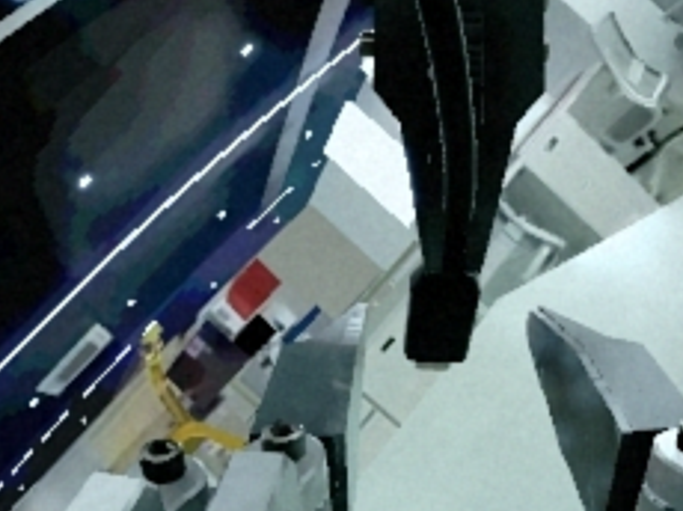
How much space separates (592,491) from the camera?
0.083m

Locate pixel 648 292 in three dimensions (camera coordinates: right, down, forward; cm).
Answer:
(23.3, 3.0, 44.0)

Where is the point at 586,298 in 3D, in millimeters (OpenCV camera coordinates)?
(228, 42, 559)

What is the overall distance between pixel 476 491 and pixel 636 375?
39.5 cm

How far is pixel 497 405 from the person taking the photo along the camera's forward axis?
21.81 inches

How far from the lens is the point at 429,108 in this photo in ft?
0.346

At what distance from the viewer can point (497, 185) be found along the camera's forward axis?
0.108 metres

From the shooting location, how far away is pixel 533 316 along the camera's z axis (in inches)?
5.01

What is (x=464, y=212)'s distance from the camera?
0.109 metres

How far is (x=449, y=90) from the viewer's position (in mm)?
88

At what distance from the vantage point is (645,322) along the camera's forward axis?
16.06 inches
